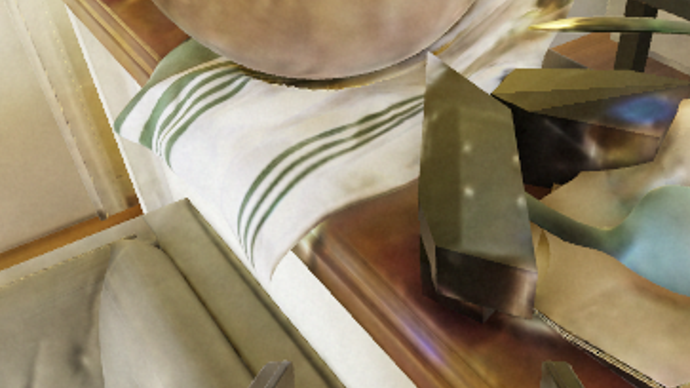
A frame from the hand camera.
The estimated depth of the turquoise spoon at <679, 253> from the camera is 29 cm.
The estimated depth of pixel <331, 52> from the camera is 41 cm.
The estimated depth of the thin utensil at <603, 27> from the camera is 42 cm.
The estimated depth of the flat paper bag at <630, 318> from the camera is 27 cm.
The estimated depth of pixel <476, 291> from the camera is 28 cm.
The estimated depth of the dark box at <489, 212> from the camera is 29 cm.
